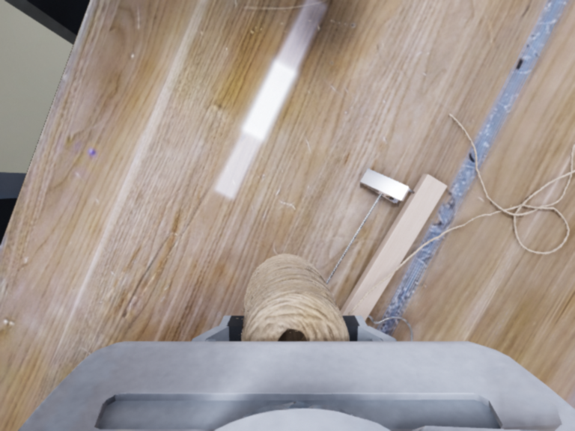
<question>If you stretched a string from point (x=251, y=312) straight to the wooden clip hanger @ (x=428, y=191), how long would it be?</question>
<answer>About 9.9 inches.</answer>
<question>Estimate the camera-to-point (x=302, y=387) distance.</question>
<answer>About 4.4 inches.</answer>
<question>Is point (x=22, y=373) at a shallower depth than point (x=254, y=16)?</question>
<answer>Nope.</answer>
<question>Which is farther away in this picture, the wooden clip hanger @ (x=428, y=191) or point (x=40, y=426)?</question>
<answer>The wooden clip hanger @ (x=428, y=191).</answer>
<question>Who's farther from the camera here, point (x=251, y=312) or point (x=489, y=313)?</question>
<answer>Point (x=489, y=313).</answer>
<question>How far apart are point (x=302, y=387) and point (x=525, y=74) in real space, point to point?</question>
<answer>About 15.8 inches.</answer>
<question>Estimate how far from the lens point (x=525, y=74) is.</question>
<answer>About 12.5 inches.</answer>
